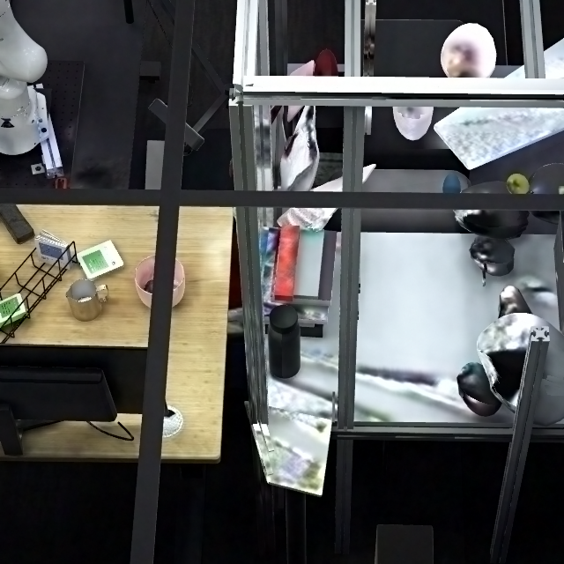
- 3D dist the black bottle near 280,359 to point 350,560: 0.8 m
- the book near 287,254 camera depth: 4.4 m
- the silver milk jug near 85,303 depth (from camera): 4.4 m
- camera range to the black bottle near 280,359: 4.3 m
